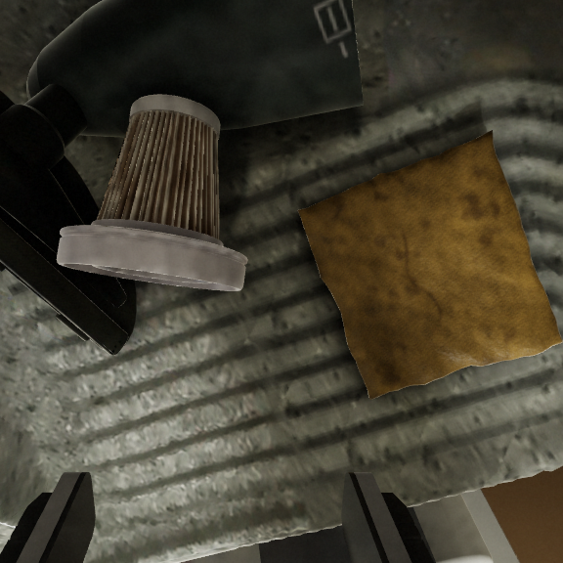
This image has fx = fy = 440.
1. Planning a pinch grasp on the brown sponge: how wide is it?
1. 114 mm 2. 28 mm 3. 56 mm
1. 114 mm
2. Compute the norm of the vector from the brown sponge at (466, 299) to the pleated vacuum filter at (180, 241).
1. 179 mm 2. 110 mm
1. 179 mm
